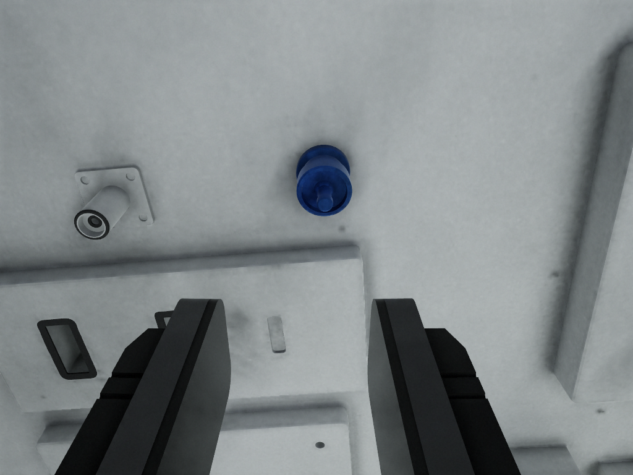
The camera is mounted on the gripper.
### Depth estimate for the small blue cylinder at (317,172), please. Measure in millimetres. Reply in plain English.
It's roughly 113 millimeters from the lens.

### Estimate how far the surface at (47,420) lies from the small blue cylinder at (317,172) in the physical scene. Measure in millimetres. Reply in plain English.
~142 millimeters

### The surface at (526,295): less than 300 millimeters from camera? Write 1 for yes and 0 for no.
1

